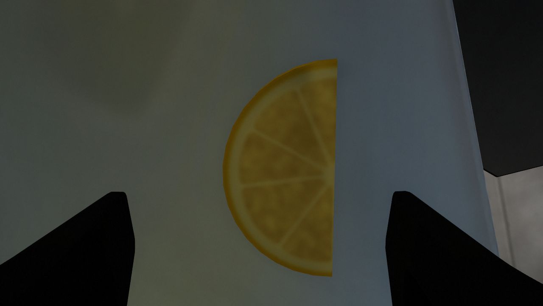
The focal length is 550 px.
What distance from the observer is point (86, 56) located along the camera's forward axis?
0.131 meters

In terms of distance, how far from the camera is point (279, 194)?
132 mm

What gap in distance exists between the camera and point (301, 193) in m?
0.132

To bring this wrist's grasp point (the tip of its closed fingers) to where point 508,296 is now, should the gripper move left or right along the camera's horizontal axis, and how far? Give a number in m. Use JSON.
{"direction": "right", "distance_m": 0.029}

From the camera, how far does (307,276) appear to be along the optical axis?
0.475ft

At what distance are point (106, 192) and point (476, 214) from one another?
3.70 inches

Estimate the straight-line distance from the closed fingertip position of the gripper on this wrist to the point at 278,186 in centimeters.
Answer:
2.6

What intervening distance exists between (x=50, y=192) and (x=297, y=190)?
6.3 centimetres

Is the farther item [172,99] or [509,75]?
[509,75]

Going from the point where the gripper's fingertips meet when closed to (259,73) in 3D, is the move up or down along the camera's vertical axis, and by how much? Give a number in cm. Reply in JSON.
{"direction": "up", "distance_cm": 3.1}

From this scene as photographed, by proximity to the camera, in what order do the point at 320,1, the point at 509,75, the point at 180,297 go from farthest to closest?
the point at 509,75, the point at 180,297, the point at 320,1

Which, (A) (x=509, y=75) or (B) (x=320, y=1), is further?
(A) (x=509, y=75)

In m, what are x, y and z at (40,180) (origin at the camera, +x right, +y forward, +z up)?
(-0.058, 0.139, -0.007)

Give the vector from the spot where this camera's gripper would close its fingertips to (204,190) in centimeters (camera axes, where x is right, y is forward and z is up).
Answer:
(-1.5, 3.3, 0.3)

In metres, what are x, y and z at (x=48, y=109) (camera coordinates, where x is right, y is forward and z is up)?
(-0.054, 0.134, 0.011)

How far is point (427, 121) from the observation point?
134 mm

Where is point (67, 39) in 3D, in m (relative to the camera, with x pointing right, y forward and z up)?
(-0.048, 0.130, 0.027)

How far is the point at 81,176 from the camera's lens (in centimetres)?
13.8

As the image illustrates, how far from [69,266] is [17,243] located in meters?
0.079

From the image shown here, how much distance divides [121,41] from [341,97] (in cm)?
5.4

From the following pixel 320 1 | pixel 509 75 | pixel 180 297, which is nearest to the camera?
pixel 320 1

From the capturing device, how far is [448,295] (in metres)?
0.073

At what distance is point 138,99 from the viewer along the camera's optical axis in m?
0.133

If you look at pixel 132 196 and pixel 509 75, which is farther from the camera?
pixel 509 75

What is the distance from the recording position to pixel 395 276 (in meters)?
0.100

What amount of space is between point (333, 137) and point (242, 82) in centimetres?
2.5
